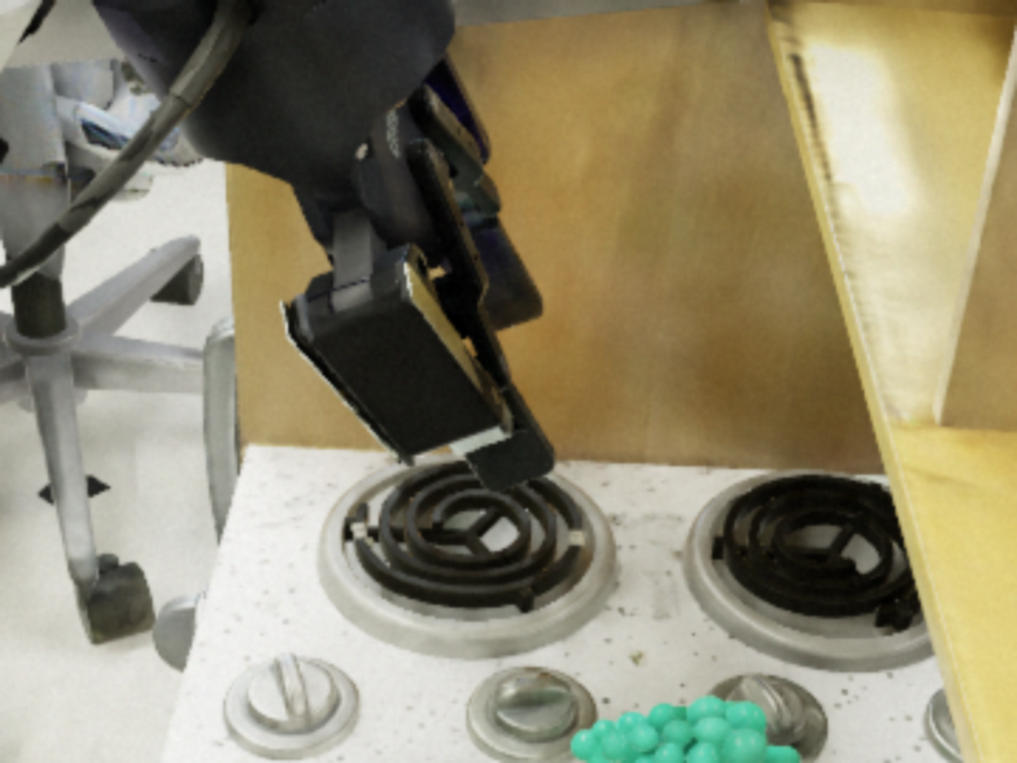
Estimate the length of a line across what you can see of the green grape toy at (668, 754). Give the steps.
True size ≈ 8.6 cm
Endpoints: (574, 754), (799, 754)
Size in the image = 799 − 574 = 225 px
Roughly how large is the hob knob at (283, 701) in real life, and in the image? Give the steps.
True size ≈ 3.3 cm
Endpoints: (262, 723), (318, 667)
Size in the image = √((318 − 262)² + (723 − 667)²) = 79 px
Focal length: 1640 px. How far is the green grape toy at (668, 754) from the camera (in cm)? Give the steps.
Depth = focal length × true size ÷ size in the image = 1640 × 8.6 ÷ 225 = 62.7 cm
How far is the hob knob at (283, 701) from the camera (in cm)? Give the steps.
Depth = focal length × true size ÷ size in the image = 1640 × 3.3 ÷ 79 = 68.5 cm
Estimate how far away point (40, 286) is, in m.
1.58
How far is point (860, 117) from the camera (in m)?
0.59
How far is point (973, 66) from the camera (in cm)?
64.3
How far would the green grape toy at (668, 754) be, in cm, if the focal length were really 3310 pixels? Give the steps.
Depth = focal length × true size ÷ size in the image = 3310 × 8.6 ÷ 225 = 126.5 cm
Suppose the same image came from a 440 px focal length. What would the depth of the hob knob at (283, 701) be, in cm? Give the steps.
Depth = focal length × true size ÷ size in the image = 440 × 3.3 ÷ 79 = 18.4 cm
